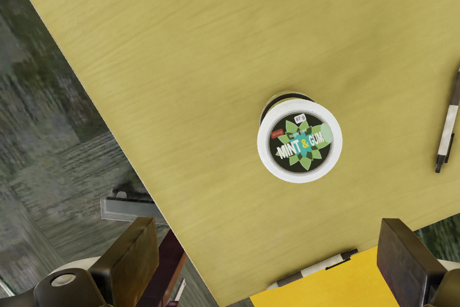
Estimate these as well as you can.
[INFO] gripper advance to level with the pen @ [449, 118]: 24.5 centimetres
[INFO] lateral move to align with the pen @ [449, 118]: 21.8 centimetres right
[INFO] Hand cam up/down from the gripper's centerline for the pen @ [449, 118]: up
